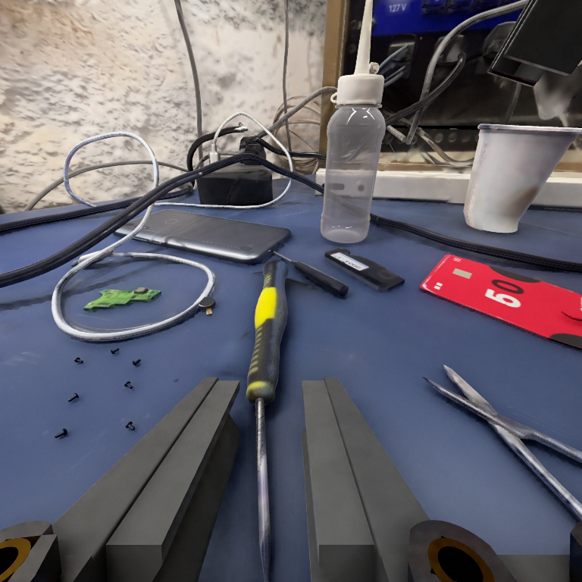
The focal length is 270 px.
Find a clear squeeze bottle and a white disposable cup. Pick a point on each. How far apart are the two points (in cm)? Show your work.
Clear squeeze bottle: pixel (357, 164), depth ≈ 19.9 cm
White disposable cup: pixel (495, 204), depth ≈ 25.1 cm
Gap across the image ≈ 14.3 cm
Depth gap = 25.1 − 19.9 = 5.2 cm
Distance = √(gap across the image² + depth gap²) = √(14.3² + 5.2²) = 15.2 cm
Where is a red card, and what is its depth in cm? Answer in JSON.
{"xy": [501, 292], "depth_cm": 16.6}
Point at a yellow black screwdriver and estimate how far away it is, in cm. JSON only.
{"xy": [267, 339], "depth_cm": 11.6}
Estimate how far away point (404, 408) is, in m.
0.105
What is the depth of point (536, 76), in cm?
12.4
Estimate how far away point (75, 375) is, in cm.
11.6
